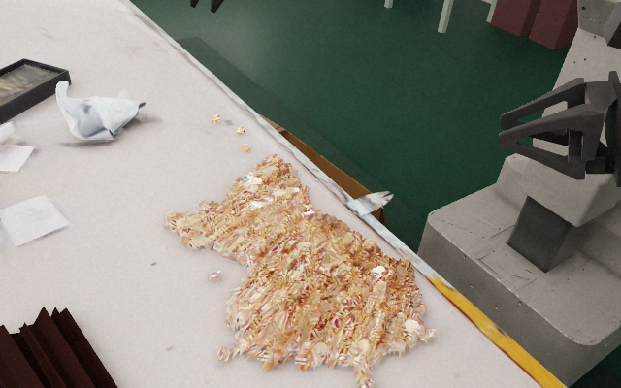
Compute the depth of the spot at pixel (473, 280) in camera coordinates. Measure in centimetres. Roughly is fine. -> 126
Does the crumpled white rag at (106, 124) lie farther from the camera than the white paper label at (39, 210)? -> yes
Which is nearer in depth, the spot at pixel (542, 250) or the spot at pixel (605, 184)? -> spot at pixel (605, 184)
